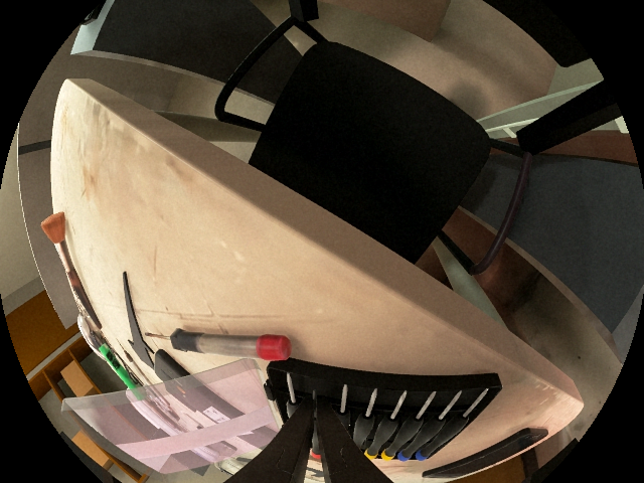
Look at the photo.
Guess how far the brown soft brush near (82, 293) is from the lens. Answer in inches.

7.4 inches

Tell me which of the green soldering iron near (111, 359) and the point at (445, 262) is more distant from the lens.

The point at (445, 262)

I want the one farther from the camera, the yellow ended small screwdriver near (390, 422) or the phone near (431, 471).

The phone

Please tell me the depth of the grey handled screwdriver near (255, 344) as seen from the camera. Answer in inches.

3.5 inches

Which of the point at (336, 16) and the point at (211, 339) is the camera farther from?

The point at (336, 16)

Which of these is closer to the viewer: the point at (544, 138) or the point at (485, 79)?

The point at (544, 138)

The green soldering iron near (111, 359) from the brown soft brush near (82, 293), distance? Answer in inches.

6.4 inches

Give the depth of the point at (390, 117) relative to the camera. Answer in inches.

11.0 inches

